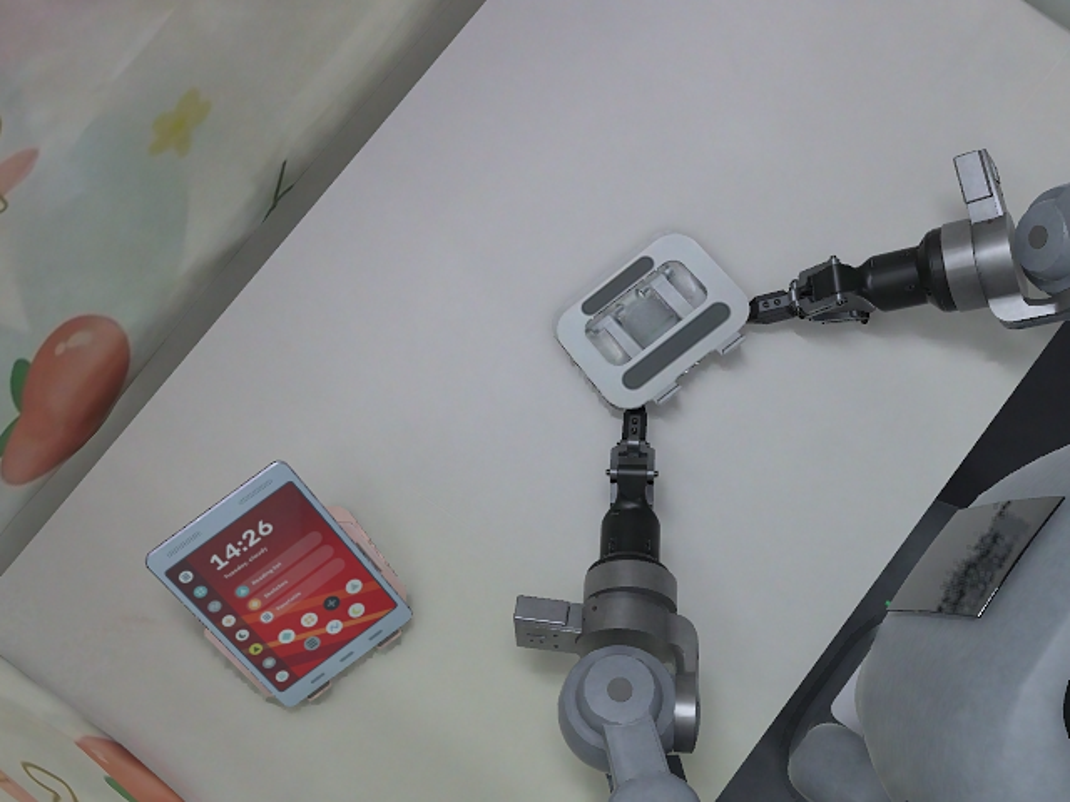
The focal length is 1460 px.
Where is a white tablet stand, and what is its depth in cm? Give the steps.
Pixel: (669, 286)
Endpoints: (585, 375), (722, 270)
Size in the image = √((722 - 585)² + (375 - 270)²) = 173 px
True size ≈ 15.3 cm
Depth = focal length · true size / size in the image = 1460 · 15.3 / 173 = 129.1 cm
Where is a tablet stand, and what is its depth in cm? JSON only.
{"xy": [370, 552], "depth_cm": 120.9}
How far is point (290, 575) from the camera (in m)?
1.181
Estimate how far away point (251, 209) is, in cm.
136.0
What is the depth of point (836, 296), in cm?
119.8
